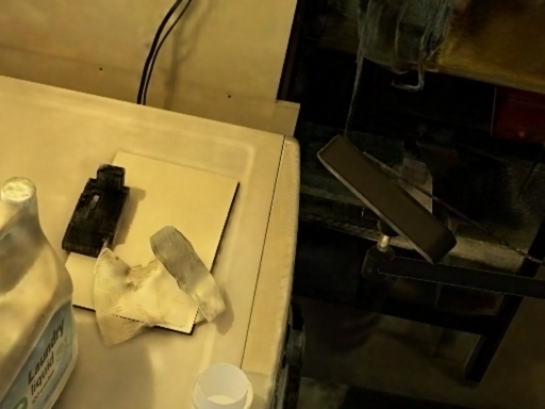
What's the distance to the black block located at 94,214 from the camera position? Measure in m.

About 1.40 m

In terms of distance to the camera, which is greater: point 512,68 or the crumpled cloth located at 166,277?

Point 512,68

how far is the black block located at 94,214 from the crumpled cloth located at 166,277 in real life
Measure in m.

About 0.13 m

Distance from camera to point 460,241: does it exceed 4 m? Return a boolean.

False

